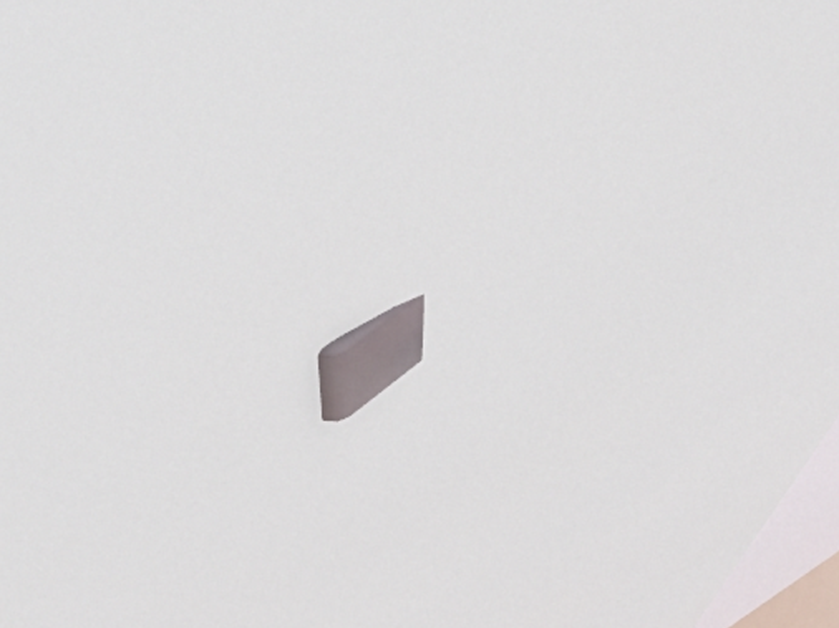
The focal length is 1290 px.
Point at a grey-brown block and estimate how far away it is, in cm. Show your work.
Location: (350, 380)
Endpoints: (320, 394), (424, 316)
Size in the image = sqrt((424 - 320)^2 + (394 - 316)^2) = 130 px
Actual size: about 3.0 cm
Distance from the camera = focal length * actual size / size in the image = 1290 * 3.0 / 130 = 29.8 cm
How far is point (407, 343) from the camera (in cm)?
30.1
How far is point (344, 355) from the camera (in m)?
0.282
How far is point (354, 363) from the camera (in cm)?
28.8
